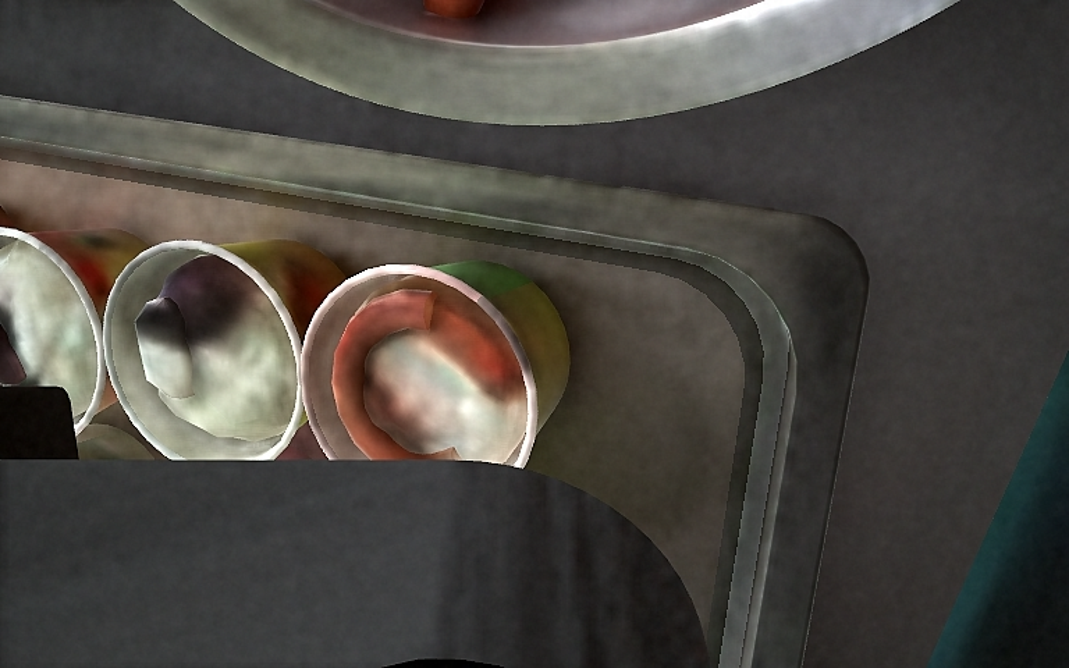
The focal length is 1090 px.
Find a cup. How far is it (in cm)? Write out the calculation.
Position in the image: (448, 345)
Edge pixels: (300, 354), (569, 367)
Size in the image = sqrt((569 - 300)^2 + (367 - 354)^2) = 269 px
Physical size ≈ 9.4 cm
Distance from the camera = focal length * physical size / size in the image = 1090 * 9.4 / 269 = 38.1 cm
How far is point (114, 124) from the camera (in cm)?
36.6
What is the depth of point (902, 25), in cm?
23.2
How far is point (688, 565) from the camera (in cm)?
40.4
